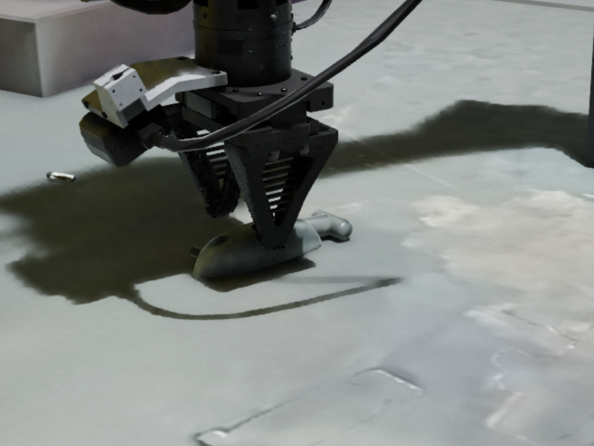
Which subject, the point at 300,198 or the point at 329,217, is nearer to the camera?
the point at 300,198

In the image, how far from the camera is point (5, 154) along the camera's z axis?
99.6 cm

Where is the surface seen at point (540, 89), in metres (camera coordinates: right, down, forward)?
(0.222, -0.122, 1.141)

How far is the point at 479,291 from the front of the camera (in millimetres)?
734

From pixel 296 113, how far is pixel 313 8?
0.802 meters

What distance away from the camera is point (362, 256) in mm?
788

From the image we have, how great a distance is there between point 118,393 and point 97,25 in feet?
2.040

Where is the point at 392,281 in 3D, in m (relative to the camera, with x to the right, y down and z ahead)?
(0.057, 0.035, 0.750)

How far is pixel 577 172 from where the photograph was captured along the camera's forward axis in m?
0.925

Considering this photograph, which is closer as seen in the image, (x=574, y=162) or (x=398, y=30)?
(x=574, y=162)

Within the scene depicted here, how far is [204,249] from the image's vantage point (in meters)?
0.763

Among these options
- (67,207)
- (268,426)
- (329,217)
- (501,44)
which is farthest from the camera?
(501,44)

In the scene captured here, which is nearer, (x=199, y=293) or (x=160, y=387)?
(x=160, y=387)

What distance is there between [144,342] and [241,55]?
0.171 metres

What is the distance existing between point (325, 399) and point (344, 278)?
147 millimetres

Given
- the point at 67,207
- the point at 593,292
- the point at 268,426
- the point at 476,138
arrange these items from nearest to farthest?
the point at 268,426 → the point at 593,292 → the point at 67,207 → the point at 476,138

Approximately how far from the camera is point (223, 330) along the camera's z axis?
0.694 m

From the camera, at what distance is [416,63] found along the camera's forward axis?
123.7 centimetres

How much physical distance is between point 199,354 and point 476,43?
73.6 cm

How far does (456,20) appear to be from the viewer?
4.650 ft

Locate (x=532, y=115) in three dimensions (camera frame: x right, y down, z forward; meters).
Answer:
(0.200, -0.091, 1.064)

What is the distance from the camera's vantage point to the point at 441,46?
1.302m

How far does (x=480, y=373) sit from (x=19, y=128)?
0.556 meters
